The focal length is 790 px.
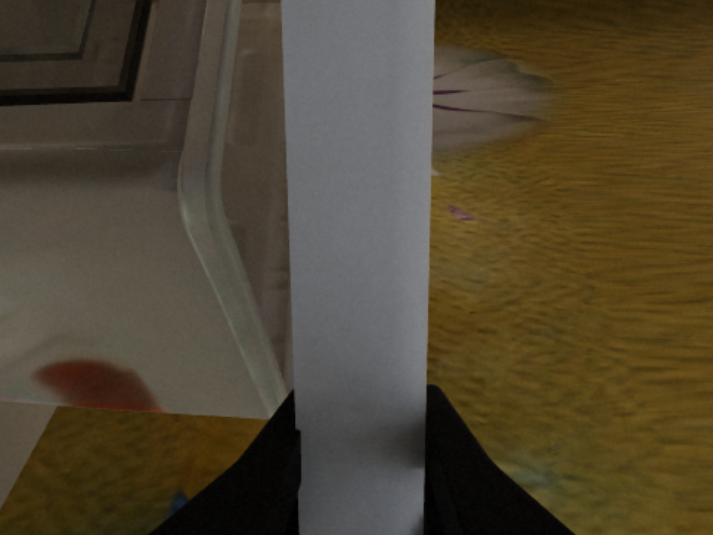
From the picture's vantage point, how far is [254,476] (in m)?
0.11

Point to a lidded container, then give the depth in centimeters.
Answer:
(350, 287), 11.8 centimeters

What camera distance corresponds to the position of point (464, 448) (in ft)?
0.38

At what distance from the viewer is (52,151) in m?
0.31

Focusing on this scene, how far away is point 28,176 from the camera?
0.31 m

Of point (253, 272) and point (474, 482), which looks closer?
point (474, 482)

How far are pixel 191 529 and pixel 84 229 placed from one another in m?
0.27

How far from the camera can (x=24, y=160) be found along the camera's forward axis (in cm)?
31.2

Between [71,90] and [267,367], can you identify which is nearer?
[71,90]

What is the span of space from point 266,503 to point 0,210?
272mm

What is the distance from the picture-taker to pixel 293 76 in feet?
0.35

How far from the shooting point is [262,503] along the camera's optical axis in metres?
0.10

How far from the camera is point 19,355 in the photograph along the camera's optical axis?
1.565 feet

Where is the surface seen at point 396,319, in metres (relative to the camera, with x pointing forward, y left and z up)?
(0.120, -0.006, -0.008)

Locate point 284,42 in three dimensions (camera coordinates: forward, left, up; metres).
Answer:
(0.106, 0.010, 0.030)

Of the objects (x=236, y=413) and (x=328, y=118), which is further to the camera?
(x=236, y=413)

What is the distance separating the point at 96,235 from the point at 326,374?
24.8 cm

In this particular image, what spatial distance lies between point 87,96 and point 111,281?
0.09 meters
